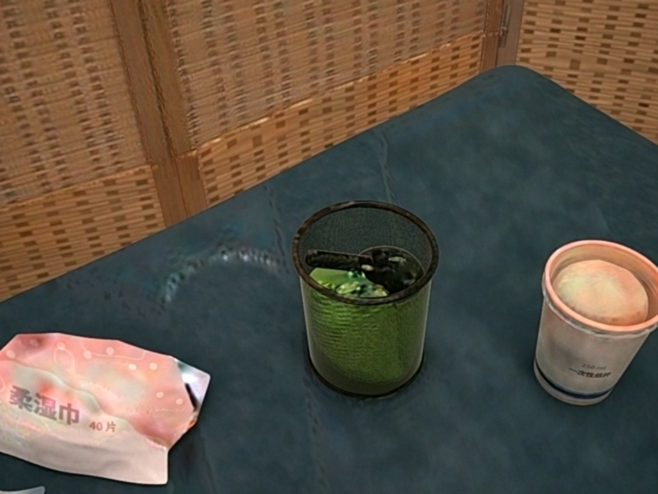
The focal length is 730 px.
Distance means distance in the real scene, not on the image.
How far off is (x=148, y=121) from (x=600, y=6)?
61.4 centimetres

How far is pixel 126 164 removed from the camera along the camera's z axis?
0.818 metres

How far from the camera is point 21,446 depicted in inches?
17.82

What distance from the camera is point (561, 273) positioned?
0.461m

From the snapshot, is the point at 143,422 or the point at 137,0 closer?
the point at 143,422

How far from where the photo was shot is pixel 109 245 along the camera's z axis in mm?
886

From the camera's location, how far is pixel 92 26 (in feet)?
2.305

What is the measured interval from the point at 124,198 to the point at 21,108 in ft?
0.519

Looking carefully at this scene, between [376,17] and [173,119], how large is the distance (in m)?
0.286

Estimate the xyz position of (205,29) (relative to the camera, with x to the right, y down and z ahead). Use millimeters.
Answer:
(-129, -228, 762)

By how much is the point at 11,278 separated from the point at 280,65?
411mm

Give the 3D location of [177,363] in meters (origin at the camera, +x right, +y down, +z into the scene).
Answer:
(-0.101, 0.077, 0.482)

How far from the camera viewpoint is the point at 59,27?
2.272ft

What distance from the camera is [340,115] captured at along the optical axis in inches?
37.48

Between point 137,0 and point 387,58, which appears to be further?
point 387,58

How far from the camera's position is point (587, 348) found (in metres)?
0.441

